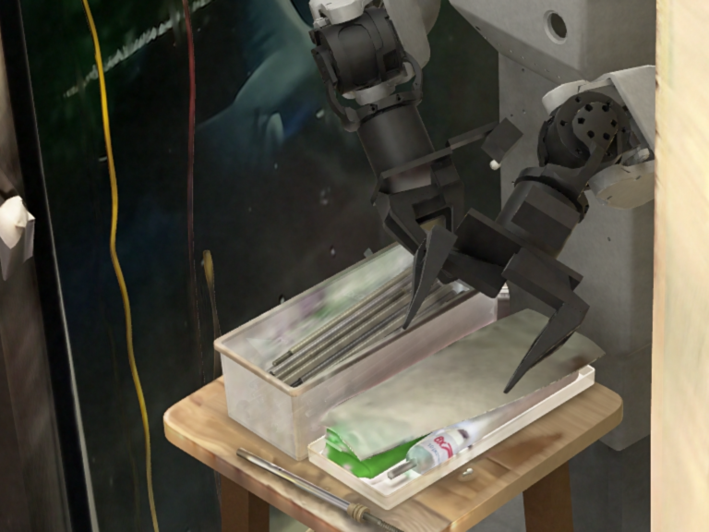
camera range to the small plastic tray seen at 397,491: 2.46 meters
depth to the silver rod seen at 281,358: 2.60 meters
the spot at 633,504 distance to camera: 2.90 meters
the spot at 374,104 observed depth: 2.48 meters
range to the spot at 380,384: 2.55 meters
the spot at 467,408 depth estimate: 2.52 meters
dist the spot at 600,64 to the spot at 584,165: 0.33 meters
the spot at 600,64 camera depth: 2.53 meters
